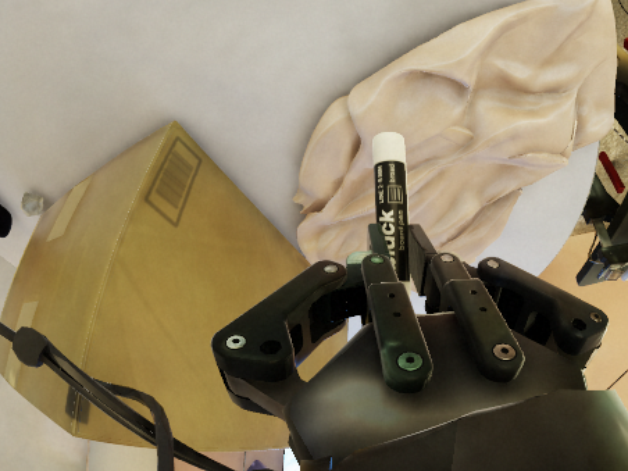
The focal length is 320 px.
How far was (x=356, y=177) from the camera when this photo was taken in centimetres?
30.5

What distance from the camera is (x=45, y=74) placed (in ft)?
0.69

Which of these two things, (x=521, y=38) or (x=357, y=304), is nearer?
(x=357, y=304)

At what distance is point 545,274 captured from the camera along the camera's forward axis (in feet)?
5.09

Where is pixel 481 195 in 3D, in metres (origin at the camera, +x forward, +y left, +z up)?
(0.308, -0.177, 0.042)

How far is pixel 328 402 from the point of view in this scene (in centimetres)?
6.7

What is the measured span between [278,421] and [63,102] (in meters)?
0.41

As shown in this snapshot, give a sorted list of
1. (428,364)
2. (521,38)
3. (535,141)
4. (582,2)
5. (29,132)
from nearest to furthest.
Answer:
(428,364), (582,2), (521,38), (535,141), (29,132)

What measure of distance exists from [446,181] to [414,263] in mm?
183

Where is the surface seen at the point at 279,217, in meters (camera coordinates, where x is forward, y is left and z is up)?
(0.387, 0.041, 0.022)

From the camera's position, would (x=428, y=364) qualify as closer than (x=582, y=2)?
Yes

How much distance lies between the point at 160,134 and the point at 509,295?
0.29m

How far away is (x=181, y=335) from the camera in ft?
0.77

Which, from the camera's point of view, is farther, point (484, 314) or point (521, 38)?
point (521, 38)

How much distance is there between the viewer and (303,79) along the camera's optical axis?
0.748 feet

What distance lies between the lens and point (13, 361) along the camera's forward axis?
0.701 feet

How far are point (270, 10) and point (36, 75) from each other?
0.820ft

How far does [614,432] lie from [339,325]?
10.2cm

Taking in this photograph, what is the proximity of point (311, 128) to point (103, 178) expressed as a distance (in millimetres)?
223

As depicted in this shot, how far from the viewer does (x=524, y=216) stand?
343mm

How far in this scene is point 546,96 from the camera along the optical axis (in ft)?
0.63

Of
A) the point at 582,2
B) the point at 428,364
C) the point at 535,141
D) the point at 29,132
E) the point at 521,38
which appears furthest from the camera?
the point at 29,132

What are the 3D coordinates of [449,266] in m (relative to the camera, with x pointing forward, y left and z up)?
(0.115, -0.051, -0.012)
